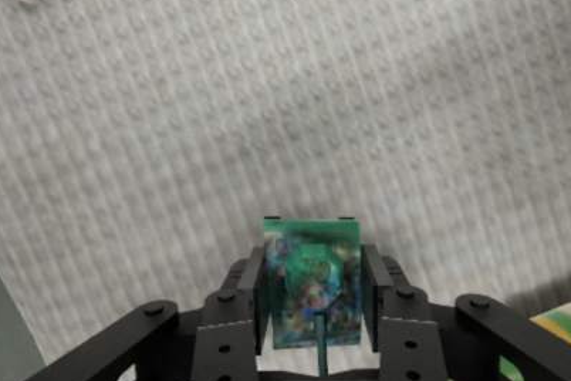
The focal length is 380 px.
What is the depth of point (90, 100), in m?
0.172
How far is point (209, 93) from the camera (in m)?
0.173
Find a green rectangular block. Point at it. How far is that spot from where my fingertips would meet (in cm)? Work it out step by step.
Where the fingertips would meet: pixel (315, 275), depth ≈ 14.7 cm
Green rectangular block: pixel (306, 256), depth ≈ 13.0 cm
Ahead = object depth - fingertip depth = 13.0 - 14.7 = -1.7 cm
Right of the fingertips ≈ -0.3 cm
Down from the fingertips ≈ -1.2 cm
Straight-line distance = √(ahead² + right² + down²) = √((-1.7)² + (-0.3)² + (-1.2)²) = 2.1 cm
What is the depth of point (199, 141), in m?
0.175
